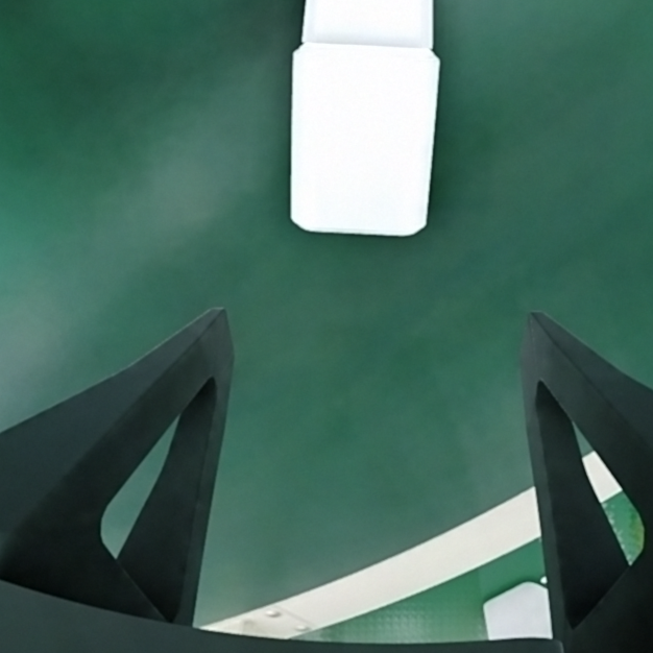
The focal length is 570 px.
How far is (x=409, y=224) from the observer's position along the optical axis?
14.9 centimetres

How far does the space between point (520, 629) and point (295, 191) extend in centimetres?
28.0

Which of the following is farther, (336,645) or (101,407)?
(101,407)

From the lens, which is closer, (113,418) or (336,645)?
(336,645)

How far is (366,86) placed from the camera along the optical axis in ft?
0.42

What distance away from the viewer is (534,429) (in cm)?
10.7

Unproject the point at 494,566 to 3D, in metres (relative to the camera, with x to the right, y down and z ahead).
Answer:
(0.092, 0.142, 0.301)

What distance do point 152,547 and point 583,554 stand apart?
0.254 feet

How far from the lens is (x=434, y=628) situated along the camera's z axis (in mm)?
344

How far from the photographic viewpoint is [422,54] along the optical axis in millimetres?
126

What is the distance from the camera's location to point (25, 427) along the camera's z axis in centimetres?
6.8

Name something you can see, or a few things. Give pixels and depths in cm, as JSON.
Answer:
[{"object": "white charger", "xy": [381, 30], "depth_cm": 13.1}]

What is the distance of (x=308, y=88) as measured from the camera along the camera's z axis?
0.13m

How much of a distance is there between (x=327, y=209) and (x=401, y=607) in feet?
0.91

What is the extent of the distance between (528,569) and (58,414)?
30.6cm

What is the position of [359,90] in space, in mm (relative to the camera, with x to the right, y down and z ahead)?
(8, -57, 130)

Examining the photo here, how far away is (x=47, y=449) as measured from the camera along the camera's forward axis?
64mm

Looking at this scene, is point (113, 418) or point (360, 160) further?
point (360, 160)
